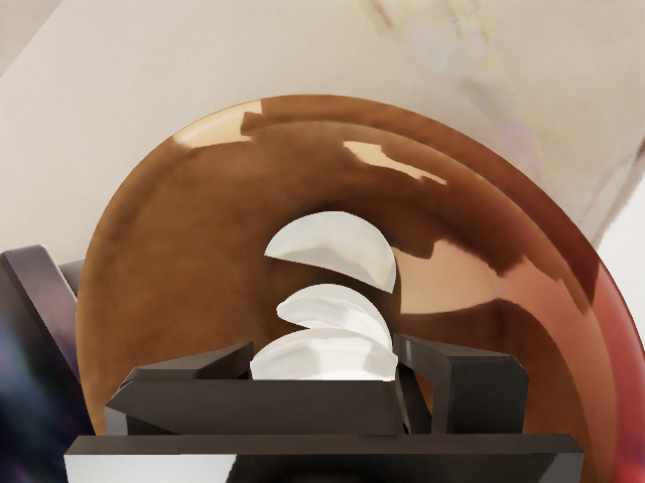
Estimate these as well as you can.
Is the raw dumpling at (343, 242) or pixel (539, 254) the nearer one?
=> Of the raw dumpling at (343, 242) and pixel (539, 254), the one in front from the camera's view is pixel (539, 254).
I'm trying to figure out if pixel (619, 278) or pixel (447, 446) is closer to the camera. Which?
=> Depth-wise, of pixel (619, 278) and pixel (447, 446), the nearer is pixel (447, 446).
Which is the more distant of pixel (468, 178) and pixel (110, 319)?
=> Depth comparison of pixel (468, 178) and pixel (110, 319): the farther is pixel (110, 319).
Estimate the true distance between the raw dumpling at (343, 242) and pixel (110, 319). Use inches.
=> A string stretched from the raw dumpling at (343, 242) to pixel (110, 319) would measure 4.2 in.
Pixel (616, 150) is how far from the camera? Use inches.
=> The estimated depth of pixel (616, 150) from the camera is 7.6 in.
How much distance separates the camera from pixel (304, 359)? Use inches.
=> From the lens, pixel (304, 359) is about 7.3 in away.
